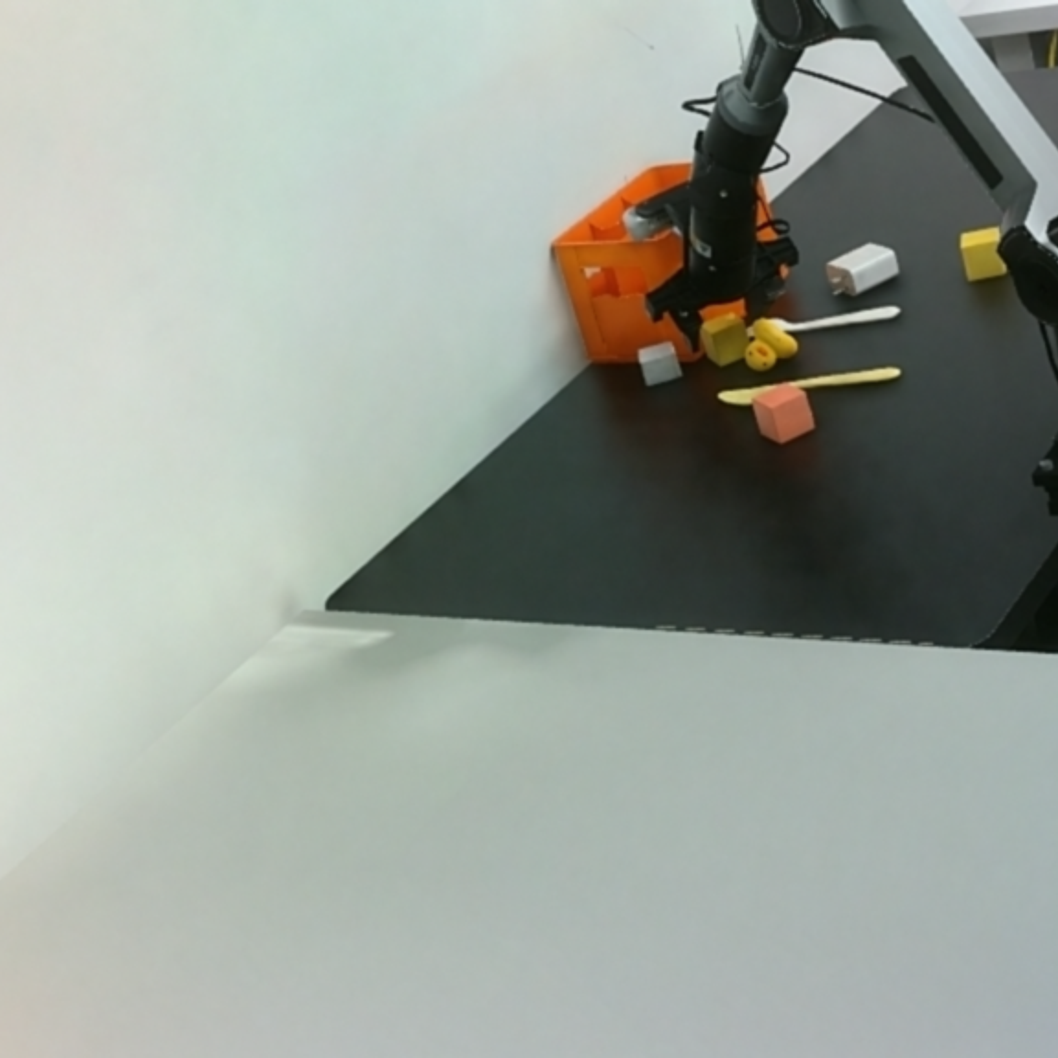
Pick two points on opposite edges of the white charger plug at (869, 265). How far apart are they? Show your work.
Real span ≈ 6.8 cm
Edges: (830, 284), (894, 254)
Span in the image = √((894 − 830)² + (284 − 254)²) = 71 px
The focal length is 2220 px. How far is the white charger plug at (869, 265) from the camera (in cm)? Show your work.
Distance from the camera = focal length × real span / span in the image = 2220 × 6.8 / 71 = 212.6 cm
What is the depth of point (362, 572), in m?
1.908
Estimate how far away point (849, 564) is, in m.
1.655
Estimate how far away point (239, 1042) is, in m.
1.344
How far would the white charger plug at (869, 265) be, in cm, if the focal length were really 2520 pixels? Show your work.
Distance from the camera = focal length × real span / span in the image = 2520 × 6.8 / 71 = 241.4 cm
